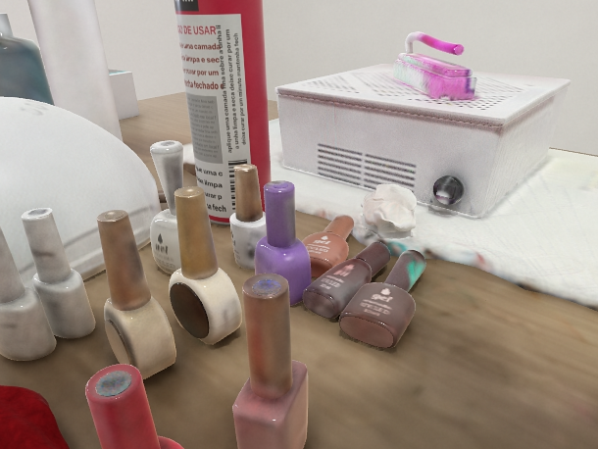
Seen from the camera, the spot at pixel (x=77, y=213) lies at a depth of 0.286m.
The camera is separated from the crumpled tissue located at (x=376, y=206) by 0.327m.
Along the camera's viewing axis, the cream polish bottle located at (x=147, y=349) is 0.207m out.
When the spot at pixel (x=390, y=35) and the spot at pixel (x=584, y=295) are compared by camera distance, the farther is the spot at pixel (x=390, y=35).
The spot at pixel (x=340, y=108) is at a depth of 0.394m.
The segment joining the cream polish bottle located at (x=147, y=349) and the crumpled tissue located at (x=376, y=206) has a length of 0.186m.
Of the spot at pixel (x=339, y=184) and the spot at pixel (x=33, y=322), the one in front from the camera's view is the spot at pixel (x=33, y=322).
The spot at pixel (x=472, y=119) appears at a camera distance of 0.324m.
